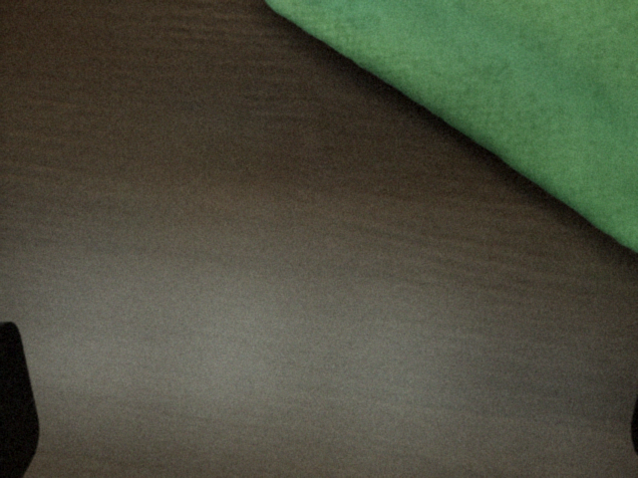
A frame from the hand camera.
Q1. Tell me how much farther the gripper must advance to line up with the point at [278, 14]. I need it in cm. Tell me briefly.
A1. Approx. 10.0 cm.

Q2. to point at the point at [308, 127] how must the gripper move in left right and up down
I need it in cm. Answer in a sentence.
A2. Move 0.6 cm to the left and 1.0 cm up.

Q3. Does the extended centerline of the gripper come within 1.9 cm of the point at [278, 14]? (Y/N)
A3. N.

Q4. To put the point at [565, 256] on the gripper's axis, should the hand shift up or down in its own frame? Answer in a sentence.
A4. To aim directly at the point at [565, 256], the end effector must shift, in its own frame, down.

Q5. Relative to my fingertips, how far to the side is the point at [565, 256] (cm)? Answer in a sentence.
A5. My estimate is 6.7 cm to the right.

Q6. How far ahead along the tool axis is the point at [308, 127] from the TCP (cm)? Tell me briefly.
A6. Approximately 9.2 cm.

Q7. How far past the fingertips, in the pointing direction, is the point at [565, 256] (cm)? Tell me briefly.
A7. The point at [565, 256]: 7.9 cm.

